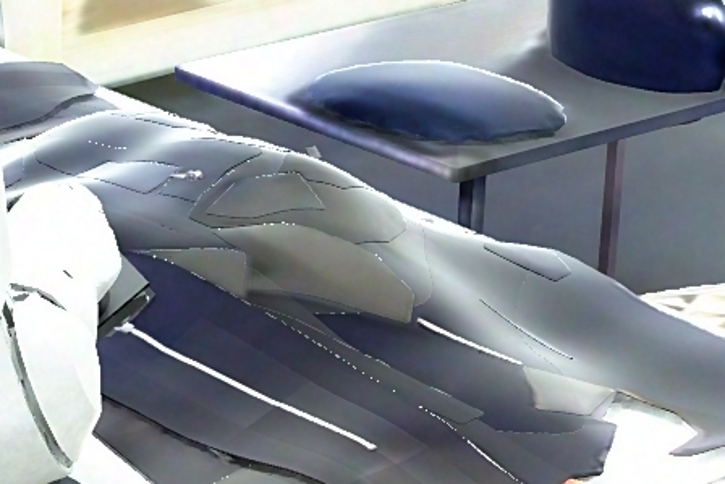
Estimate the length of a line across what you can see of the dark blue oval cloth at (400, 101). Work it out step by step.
True span ≈ 32.9 cm
Edge pixels: (315, 101), (555, 101)
Span in the image = 555 - 315 = 240 px
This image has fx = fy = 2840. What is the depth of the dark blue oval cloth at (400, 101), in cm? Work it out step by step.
Depth = focal length · true span / span in the image = 2840 · 32.9 / 240 = 389.3 cm
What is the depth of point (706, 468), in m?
2.328
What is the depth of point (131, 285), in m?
2.300
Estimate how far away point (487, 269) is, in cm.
262.6
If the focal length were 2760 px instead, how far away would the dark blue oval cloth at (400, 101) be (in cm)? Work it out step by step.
Depth = focal length · true span / span in the image = 2760 · 32.9 / 240 = 378.4 cm
